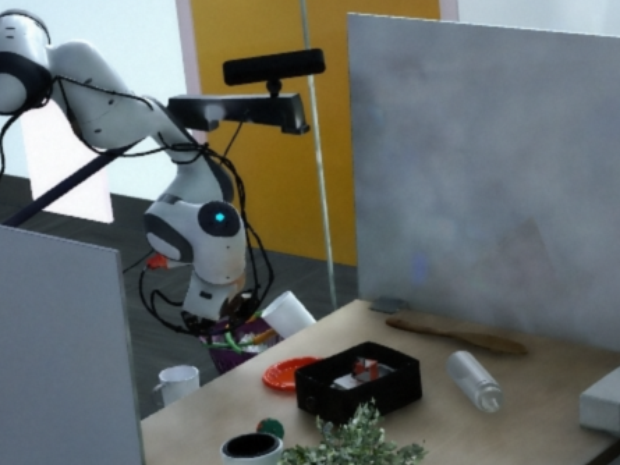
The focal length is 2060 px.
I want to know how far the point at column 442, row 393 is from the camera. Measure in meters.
Approximately 3.40 m.
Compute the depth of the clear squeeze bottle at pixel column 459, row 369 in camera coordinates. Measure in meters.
Approximately 3.38 m.
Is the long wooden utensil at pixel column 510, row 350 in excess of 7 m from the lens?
No.
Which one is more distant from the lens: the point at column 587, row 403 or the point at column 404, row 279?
The point at column 404, row 279.
